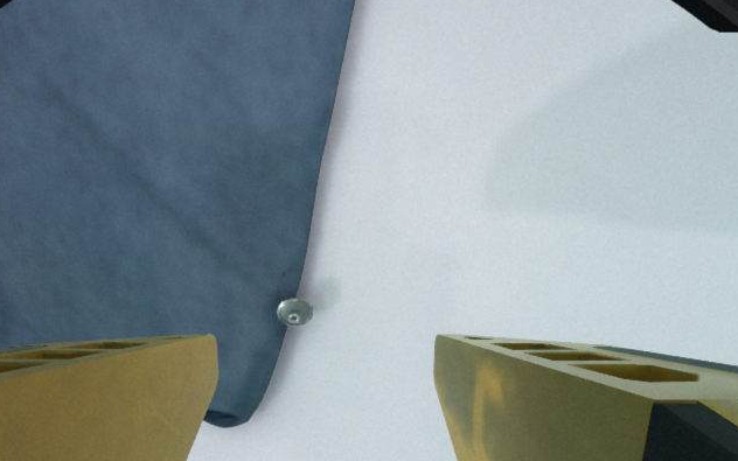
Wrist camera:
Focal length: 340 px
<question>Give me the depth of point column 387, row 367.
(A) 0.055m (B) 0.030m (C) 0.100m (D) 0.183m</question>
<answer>(D)</answer>
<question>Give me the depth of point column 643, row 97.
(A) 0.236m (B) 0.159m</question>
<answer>(B)</answer>
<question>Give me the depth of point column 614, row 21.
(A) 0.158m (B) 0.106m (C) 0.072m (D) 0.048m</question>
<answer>(A)</answer>
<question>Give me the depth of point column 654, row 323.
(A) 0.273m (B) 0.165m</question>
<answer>(B)</answer>
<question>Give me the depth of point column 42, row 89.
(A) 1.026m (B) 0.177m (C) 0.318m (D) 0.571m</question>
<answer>(B)</answer>
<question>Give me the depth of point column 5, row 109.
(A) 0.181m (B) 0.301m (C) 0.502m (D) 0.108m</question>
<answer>(A)</answer>
